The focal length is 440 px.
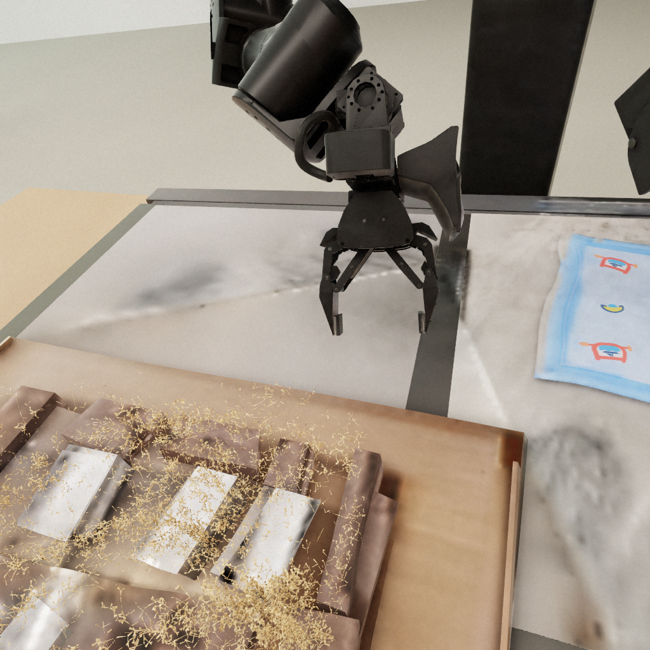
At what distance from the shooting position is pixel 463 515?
355 millimetres

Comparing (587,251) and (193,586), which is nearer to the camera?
(193,586)

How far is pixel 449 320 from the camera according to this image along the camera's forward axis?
1.741ft

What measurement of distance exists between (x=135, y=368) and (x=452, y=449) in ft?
1.220

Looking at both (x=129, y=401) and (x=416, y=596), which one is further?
(x=129, y=401)

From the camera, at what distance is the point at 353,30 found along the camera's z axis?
1.341ft

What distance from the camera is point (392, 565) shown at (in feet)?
1.105

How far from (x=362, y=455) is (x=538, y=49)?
0.637 m

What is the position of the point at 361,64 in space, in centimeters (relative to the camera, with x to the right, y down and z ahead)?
(3.4, -24.0, 40.4)

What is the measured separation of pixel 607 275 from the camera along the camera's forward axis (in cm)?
53.9

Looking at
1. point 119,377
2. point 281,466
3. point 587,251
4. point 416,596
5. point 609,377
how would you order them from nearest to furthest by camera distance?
1. point 416,596
2. point 281,466
3. point 609,377
4. point 119,377
5. point 587,251

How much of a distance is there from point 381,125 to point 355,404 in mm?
262

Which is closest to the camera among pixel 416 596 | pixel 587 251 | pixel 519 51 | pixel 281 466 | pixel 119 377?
pixel 416 596

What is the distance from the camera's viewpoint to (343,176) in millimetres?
340

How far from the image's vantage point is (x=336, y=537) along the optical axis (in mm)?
329

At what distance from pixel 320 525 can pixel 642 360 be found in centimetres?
35.9

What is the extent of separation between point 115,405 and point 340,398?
229mm

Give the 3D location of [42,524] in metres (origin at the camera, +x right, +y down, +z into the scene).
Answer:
(-0.226, 0.160, 0.352)

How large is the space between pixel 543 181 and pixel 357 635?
0.740 m

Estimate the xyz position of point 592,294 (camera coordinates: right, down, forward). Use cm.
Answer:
(31.6, -3.6, 51.9)

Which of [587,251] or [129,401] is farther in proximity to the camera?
[587,251]

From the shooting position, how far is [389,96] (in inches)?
14.95

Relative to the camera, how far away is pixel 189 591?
13.26 inches
